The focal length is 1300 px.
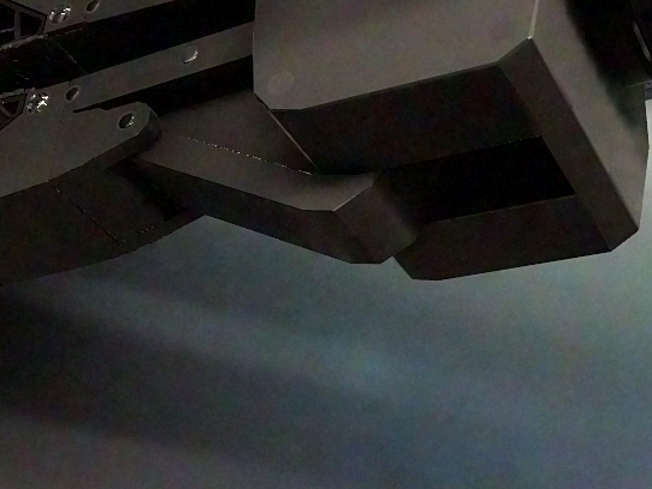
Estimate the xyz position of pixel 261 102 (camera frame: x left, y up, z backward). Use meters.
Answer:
(0.010, 0.021, -0.194)

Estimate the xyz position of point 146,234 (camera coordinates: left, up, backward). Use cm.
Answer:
(3.4, 0.2, -24.5)

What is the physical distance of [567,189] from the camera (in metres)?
0.205

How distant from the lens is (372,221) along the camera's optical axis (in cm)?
20.6

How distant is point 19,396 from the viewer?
314mm

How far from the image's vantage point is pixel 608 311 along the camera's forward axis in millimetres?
419

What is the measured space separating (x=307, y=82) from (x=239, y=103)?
1.56 inches

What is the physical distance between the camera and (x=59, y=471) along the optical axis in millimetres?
311

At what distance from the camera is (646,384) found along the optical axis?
0.413 metres

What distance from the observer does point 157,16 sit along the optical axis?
0.243 m

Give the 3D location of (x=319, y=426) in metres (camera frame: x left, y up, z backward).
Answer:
(0.002, -0.048, -0.350)

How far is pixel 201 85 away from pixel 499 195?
57 millimetres

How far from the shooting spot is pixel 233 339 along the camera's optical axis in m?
0.349

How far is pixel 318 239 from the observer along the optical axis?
21.4cm
